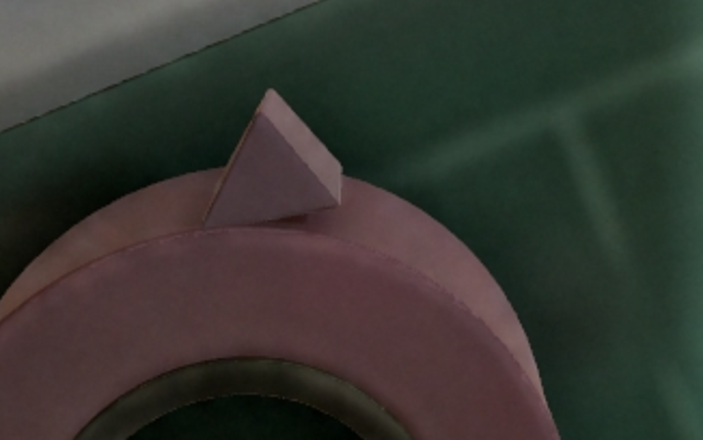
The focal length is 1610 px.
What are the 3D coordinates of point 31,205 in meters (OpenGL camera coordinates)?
(-0.023, 0.001, -0.115)

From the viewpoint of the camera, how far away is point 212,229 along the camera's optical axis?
3.67 inches

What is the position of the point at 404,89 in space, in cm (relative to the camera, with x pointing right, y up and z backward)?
(0.4, 0.9, -11.3)

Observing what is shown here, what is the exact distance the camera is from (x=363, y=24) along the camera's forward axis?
0.113 m

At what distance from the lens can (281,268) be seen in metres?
0.094

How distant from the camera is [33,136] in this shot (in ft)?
0.374

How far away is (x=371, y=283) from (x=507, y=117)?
0.082ft

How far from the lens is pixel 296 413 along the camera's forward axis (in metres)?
0.118

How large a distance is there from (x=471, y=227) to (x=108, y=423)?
0.105 ft

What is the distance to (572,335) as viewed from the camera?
11.7 centimetres

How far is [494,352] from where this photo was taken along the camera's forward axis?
9.4 centimetres

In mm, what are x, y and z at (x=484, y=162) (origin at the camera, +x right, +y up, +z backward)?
(9, 4, -115)

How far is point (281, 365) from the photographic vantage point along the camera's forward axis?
0.313 feet

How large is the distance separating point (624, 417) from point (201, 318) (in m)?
0.038

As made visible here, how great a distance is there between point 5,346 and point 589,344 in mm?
44

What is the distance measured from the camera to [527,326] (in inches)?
4.60

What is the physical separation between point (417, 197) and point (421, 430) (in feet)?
0.077
